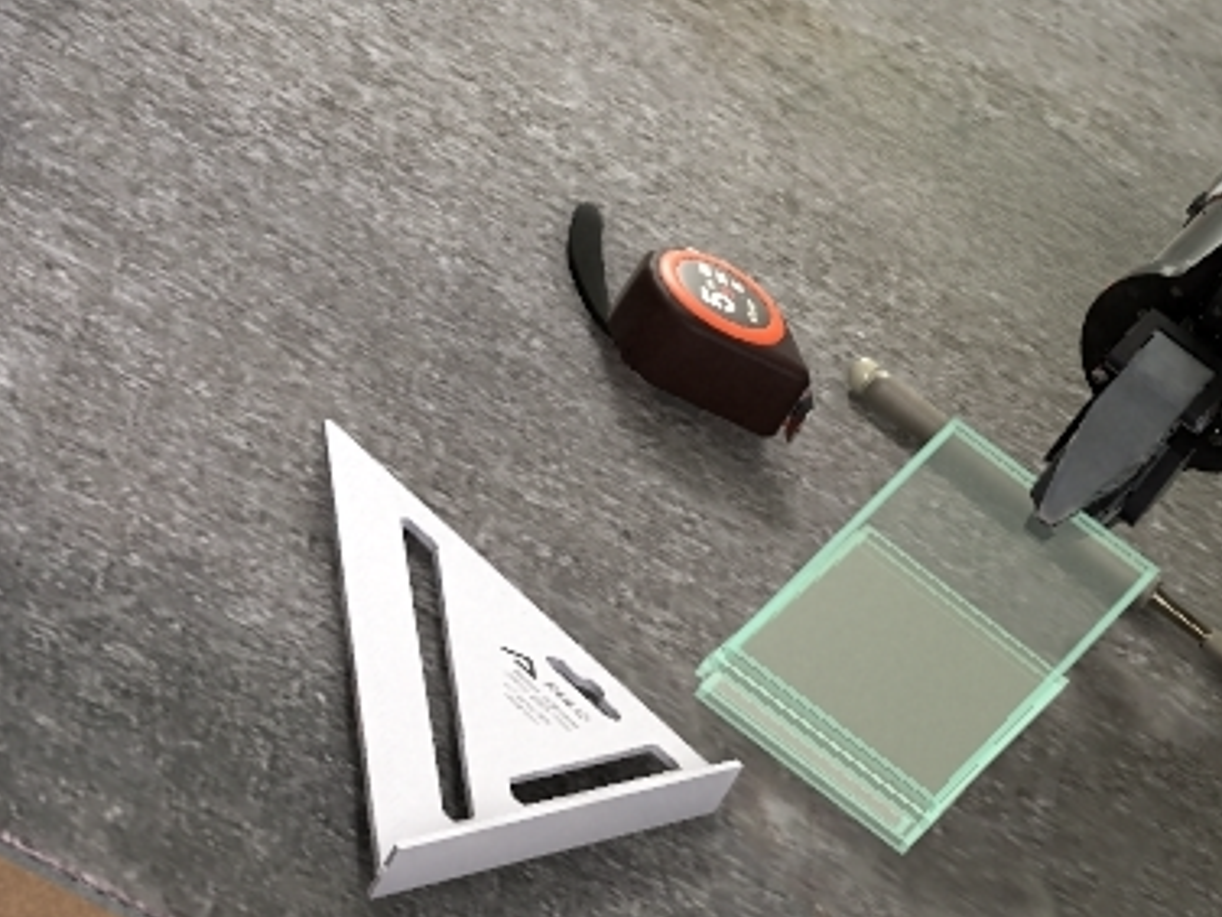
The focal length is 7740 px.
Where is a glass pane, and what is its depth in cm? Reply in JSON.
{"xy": [752, 726], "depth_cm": 253.7}
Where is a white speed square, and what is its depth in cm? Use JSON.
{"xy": [511, 717], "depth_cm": 244.3}
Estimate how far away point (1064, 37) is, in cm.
318.3
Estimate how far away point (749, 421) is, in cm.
270.4
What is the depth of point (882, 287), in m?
2.88
